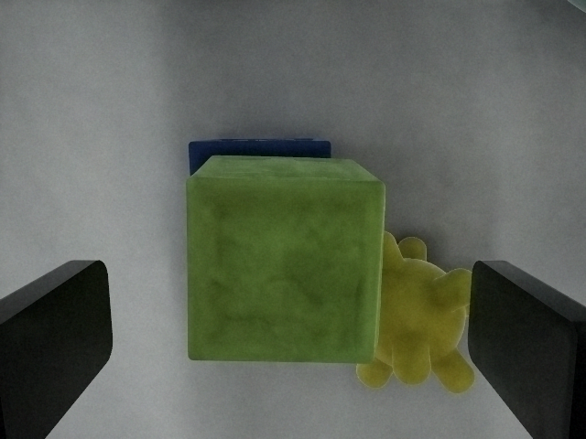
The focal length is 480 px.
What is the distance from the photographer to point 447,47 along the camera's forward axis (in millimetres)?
225

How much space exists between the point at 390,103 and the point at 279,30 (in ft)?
0.205

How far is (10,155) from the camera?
23.3cm

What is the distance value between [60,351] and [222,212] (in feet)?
0.190

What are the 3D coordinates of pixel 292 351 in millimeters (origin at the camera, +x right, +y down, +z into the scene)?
(0, 38, 137)

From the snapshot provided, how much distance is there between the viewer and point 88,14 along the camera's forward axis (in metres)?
0.221

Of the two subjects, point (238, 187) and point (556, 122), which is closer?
point (238, 187)

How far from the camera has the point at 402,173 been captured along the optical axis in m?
0.236

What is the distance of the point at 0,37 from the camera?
22.3 cm

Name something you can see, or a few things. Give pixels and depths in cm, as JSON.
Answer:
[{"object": "light green block", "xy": [247, 288], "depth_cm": 13.2}]

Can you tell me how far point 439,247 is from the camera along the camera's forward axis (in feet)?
0.797

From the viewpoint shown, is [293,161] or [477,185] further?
[477,185]

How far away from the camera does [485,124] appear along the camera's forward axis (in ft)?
0.761

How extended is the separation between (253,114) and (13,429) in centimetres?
18.3

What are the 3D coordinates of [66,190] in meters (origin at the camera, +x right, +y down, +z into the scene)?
(-0.112, -0.014, 0.236)

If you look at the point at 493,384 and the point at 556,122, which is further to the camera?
the point at 556,122

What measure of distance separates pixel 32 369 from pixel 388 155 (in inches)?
7.53

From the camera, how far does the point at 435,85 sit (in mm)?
228
